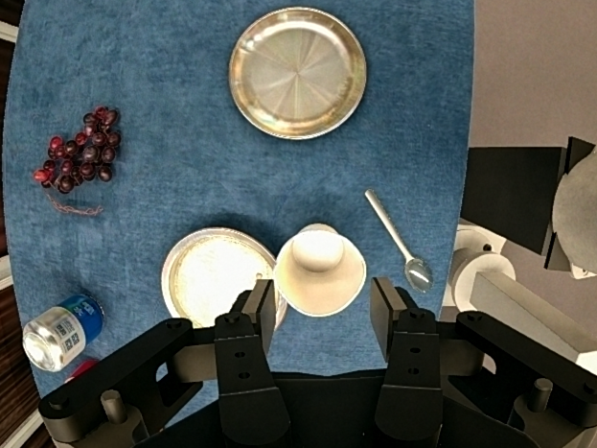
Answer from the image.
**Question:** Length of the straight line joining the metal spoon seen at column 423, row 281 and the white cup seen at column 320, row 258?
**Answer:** The straight-line distance between the metal spoon seen at column 423, row 281 and the white cup seen at column 320, row 258 is 12.0 centimeters.

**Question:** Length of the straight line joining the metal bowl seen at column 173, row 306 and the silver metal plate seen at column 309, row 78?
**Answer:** The straight-line distance between the metal bowl seen at column 173, row 306 and the silver metal plate seen at column 309, row 78 is 28.0 centimeters.

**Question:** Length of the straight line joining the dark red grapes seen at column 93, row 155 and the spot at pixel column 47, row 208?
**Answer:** The straight-line distance between the dark red grapes seen at column 93, row 155 and the spot at pixel column 47, row 208 is 13.0 centimeters.

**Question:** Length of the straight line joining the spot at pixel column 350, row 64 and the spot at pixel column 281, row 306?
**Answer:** The straight-line distance between the spot at pixel column 350, row 64 and the spot at pixel column 281, row 306 is 25.6 centimeters.

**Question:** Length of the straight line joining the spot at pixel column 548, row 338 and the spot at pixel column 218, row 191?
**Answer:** The straight-line distance between the spot at pixel column 548, row 338 and the spot at pixel column 218, row 191 is 53.8 centimeters.

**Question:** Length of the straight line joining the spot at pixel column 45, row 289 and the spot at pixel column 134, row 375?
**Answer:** The straight-line distance between the spot at pixel column 45, row 289 and the spot at pixel column 134, row 375 is 45.8 centimeters.

